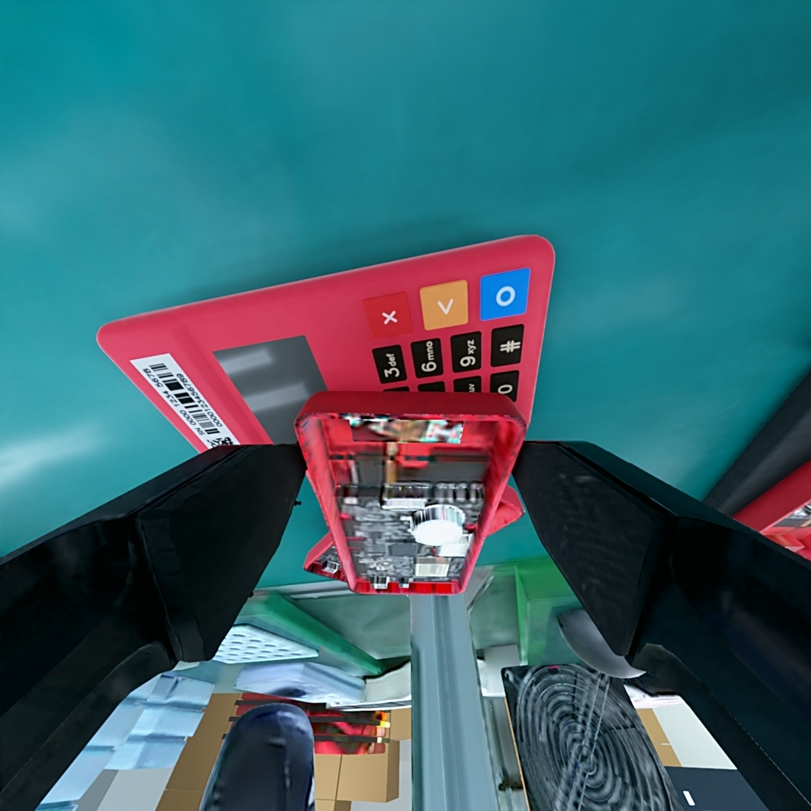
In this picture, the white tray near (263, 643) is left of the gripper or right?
Left.
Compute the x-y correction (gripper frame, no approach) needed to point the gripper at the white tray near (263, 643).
Left by 0.163 m; down by 0.297 m.
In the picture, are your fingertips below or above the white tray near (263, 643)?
Above.
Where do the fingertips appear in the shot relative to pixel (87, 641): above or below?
Above.
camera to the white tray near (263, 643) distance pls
0.274 m.
